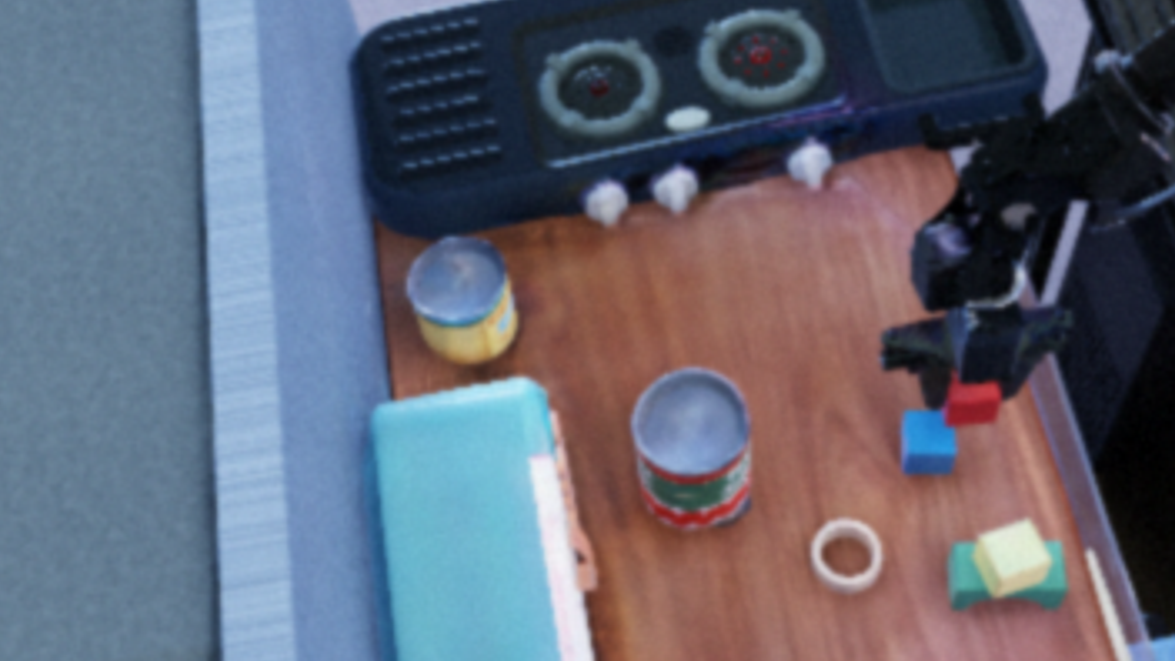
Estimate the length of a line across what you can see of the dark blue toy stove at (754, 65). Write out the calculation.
Actual span ≈ 47.1 cm
Endpoints: (357, 145), (1024, 12)
Apparent span = √((1024 - 357)² + (145 - 12)²) = 680 px
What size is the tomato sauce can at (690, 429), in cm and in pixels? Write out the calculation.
Actual span ≈ 9.9 cm
Endpoints: (690, 368), (690, 527)
Apparent span = 527 - 368 = 159 px
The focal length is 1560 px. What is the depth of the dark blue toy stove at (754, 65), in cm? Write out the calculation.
Distance from the camera = focal length · actual span / apparent span = 1560 · 47.1 / 680 = 108.1 cm
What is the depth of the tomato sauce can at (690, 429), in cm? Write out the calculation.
Distance from the camera = focal length · actual span / apparent span = 1560 · 9.9 / 159 = 97.1 cm
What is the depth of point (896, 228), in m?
1.042
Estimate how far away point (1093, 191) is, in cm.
71.8
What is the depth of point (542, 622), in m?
0.773
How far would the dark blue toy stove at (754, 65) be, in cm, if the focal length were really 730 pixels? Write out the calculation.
Distance from the camera = focal length · actual span / apparent span = 730 · 47.1 / 680 = 50.6 cm
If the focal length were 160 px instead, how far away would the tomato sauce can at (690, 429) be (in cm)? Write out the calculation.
Distance from the camera = focal length · actual span / apparent span = 160 · 9.9 / 159 = 10.0 cm
